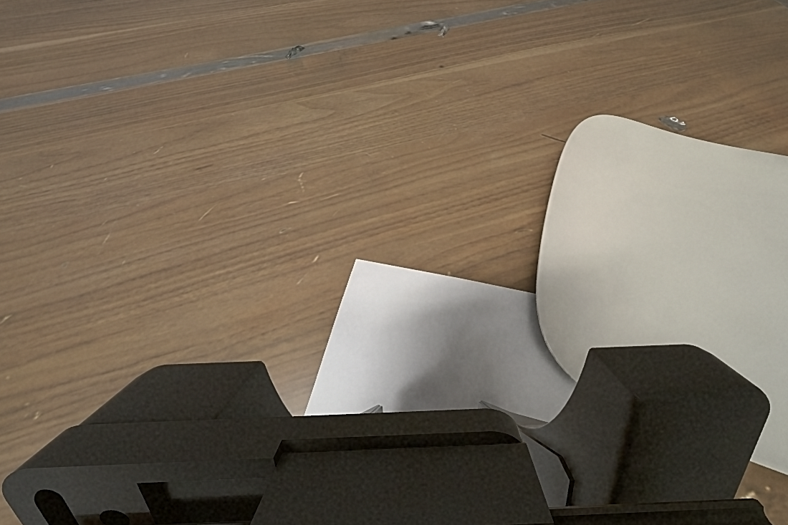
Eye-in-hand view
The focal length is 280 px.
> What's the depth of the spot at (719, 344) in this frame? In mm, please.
~169 millimetres
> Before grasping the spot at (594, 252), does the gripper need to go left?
No
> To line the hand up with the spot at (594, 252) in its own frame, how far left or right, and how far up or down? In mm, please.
Right 115 millimetres; up 55 millimetres
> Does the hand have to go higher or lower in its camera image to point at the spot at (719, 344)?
Up
